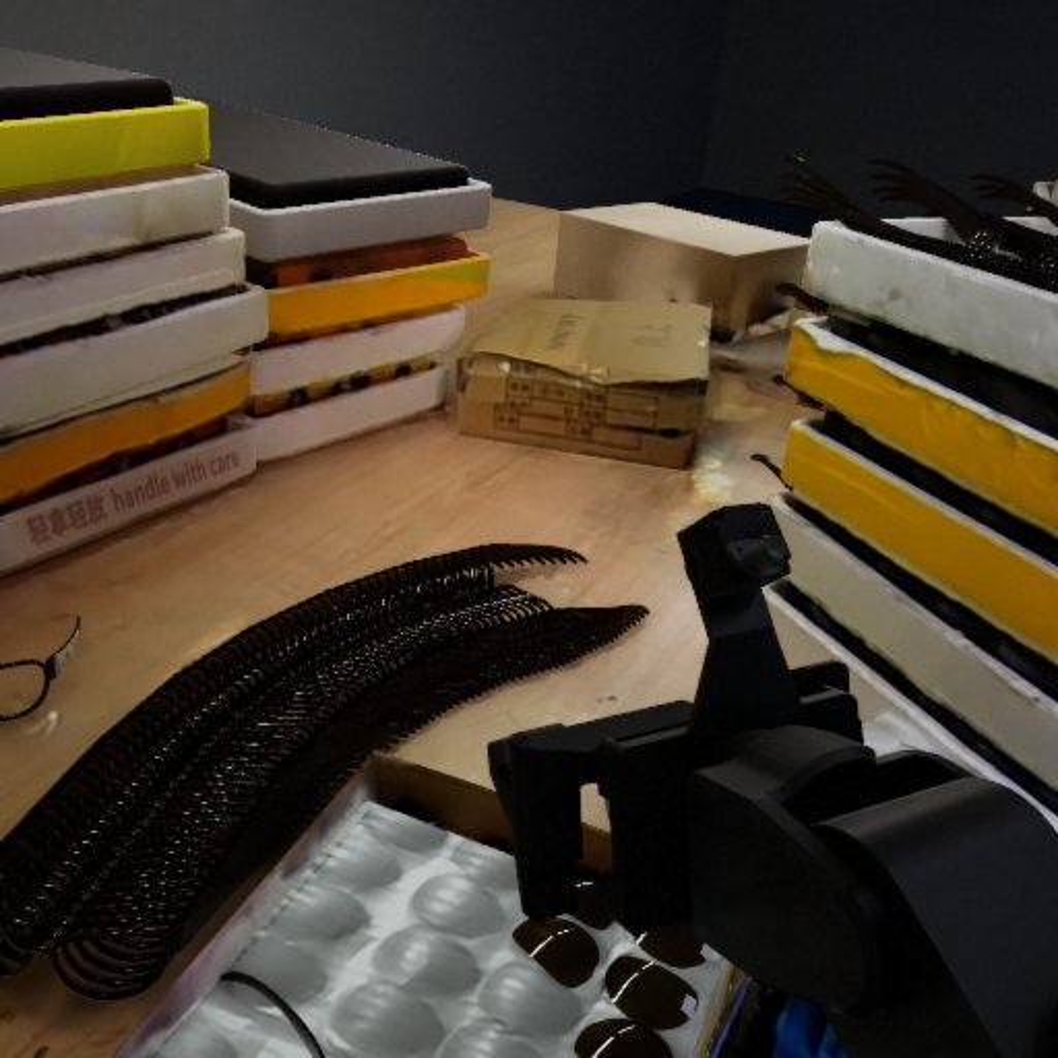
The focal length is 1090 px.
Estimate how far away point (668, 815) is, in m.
0.361
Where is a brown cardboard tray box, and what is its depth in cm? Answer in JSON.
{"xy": [410, 780], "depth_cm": 80.0}
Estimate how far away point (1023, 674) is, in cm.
79.5
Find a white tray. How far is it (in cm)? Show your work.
Location: (889, 275)
Endpoints: (924, 336), (952, 262)
Size in the image = sqrt((952 - 924)^2 + (336 - 262)^2) = 79 px
True size: about 5.5 cm
Distance = focal length * true size / size in the image = 1090 * 5.5 / 79 = 75.9 cm
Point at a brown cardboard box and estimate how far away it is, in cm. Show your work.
Location: (525, 362)
Endpoints: (456, 374), (706, 388)
Size in the image = sqrt((706 - 456)^2 + (388 - 374)^2) = 250 px
True size: about 33.1 cm
Distance = focal length * true size / size in the image = 1090 * 33.1 / 250 = 144.3 cm
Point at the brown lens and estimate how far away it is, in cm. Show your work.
Location: (658, 1003)
Endpoints: (605, 972), (692, 1015)
Size in the image = sqrt((692 - 605)^2 + (1015 - 972)^2) = 97 px
True size: about 5.8 cm
Distance = focal length * true size / size in the image = 1090 * 5.8 / 97 = 65.2 cm
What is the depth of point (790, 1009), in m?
0.958
